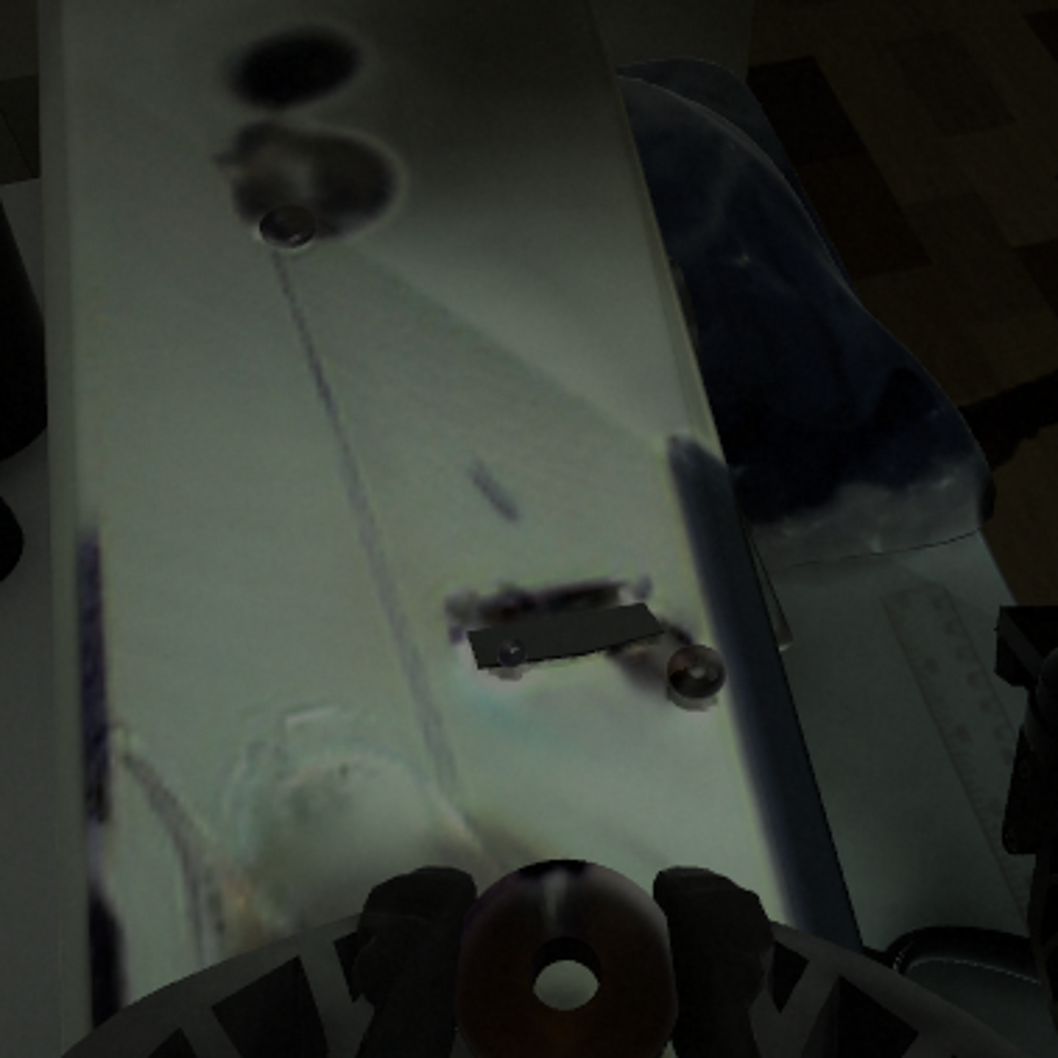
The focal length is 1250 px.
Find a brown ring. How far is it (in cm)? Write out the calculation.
Position in the image: (629, 942)
Opposite edges: (458, 965), (672, 965)
Span in pixels = 672 - 458 = 214 px
True span ≈ 1.9 cm
Distance from the camera = focal length * true span / span in pixels = 1250 * 1.9 / 214 = 11.1 cm
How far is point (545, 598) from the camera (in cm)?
17.4
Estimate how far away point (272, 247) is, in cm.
21.2
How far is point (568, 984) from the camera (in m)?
0.14
